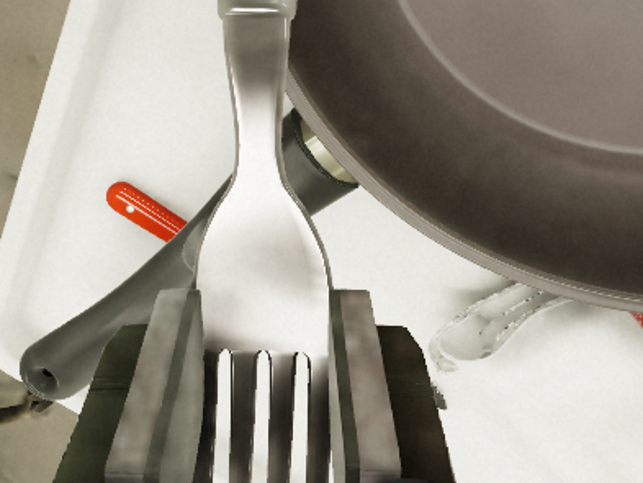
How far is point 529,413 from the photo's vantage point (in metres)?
0.324

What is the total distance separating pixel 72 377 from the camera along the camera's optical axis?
32.0 cm

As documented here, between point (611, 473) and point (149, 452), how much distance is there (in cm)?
29.1

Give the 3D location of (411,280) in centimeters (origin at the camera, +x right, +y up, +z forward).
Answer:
(4.4, -1.7, 34.4)

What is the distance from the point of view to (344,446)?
0.086 m

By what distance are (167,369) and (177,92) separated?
245 millimetres

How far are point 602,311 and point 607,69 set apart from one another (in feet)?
0.318

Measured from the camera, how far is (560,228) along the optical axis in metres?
0.276

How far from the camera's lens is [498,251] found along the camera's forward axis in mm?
262

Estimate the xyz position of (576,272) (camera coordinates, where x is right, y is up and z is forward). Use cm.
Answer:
(9.6, -1.0, 26.2)

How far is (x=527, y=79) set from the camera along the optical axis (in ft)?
0.899

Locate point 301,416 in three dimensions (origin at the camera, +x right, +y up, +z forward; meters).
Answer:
(-0.012, -0.097, 0.411)

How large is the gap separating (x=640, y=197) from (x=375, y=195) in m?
0.111

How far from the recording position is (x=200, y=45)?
0.992ft

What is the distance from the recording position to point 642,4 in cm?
24.8

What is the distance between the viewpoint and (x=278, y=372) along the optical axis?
11.6 centimetres
